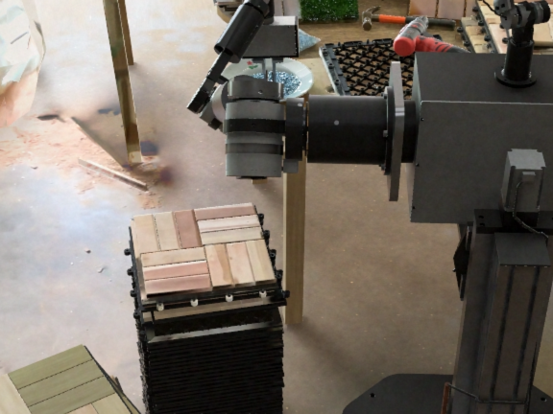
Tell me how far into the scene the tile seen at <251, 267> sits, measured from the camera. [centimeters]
255 centimeters
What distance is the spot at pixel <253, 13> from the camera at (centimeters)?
244 centimeters
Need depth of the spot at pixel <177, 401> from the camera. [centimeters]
263 centimeters
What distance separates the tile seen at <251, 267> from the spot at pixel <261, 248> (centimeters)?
7 centimeters
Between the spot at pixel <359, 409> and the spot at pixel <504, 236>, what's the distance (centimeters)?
81 centimeters
